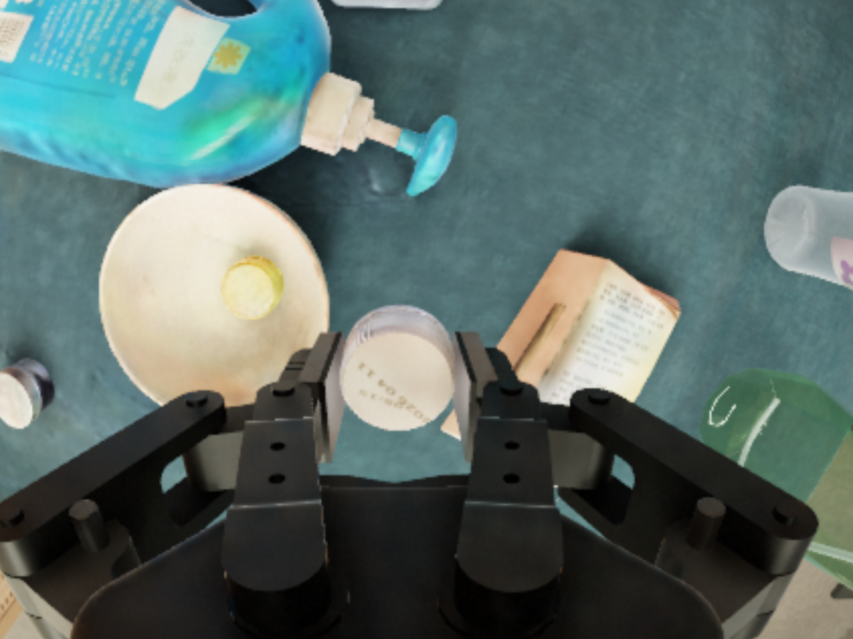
What is the Euclidean distance from the gripper fingertips to the blue detergent bottle at pixel [75, 89]? Round it. It measures 0.19 m.
